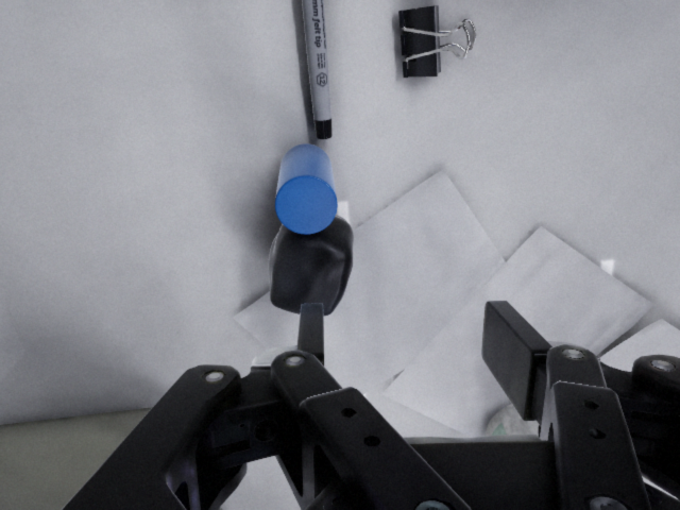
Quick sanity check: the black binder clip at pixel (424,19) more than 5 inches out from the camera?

Yes.

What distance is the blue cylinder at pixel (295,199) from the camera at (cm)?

23.4 centimeters.

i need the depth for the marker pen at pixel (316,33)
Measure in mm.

247 millimeters.

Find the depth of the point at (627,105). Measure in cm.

28.5 centimeters.

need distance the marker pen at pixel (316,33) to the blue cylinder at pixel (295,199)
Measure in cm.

8.5 centimeters.

